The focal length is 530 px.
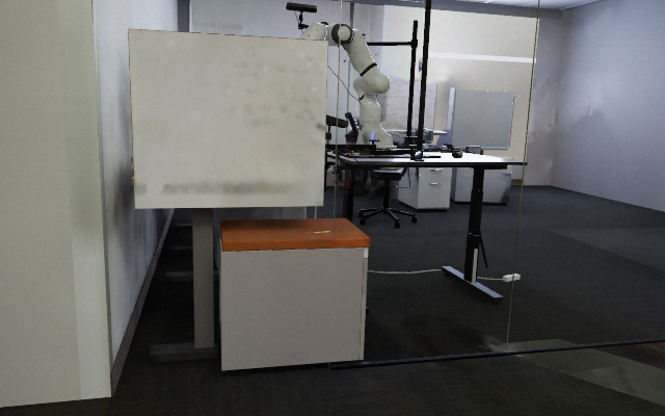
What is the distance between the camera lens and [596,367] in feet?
7.42

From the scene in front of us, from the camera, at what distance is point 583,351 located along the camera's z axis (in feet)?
7.94

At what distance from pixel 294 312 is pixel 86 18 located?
49.85 inches

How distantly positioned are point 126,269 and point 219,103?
2.901 feet

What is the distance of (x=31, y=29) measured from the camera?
1.64 metres

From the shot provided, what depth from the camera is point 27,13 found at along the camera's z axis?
5.358 feet

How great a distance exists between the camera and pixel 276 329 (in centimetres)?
208.1

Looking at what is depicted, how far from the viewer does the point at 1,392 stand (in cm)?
182.5

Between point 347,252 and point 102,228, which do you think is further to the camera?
point 347,252

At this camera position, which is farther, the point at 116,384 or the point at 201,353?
the point at 201,353

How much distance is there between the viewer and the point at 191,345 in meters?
2.24

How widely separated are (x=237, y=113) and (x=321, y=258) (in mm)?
642

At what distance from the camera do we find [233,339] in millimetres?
2049

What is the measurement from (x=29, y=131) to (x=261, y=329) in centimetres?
107.0

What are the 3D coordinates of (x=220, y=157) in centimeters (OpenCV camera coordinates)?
(-42.4, -19.1, 199.8)

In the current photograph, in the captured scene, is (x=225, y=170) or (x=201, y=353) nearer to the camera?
(x=225, y=170)

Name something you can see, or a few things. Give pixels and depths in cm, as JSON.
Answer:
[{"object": "drawer pedestal", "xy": [261, 320], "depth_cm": 206.0}]

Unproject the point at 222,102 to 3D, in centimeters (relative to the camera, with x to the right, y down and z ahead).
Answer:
(-40.9, -39.3, 196.2)
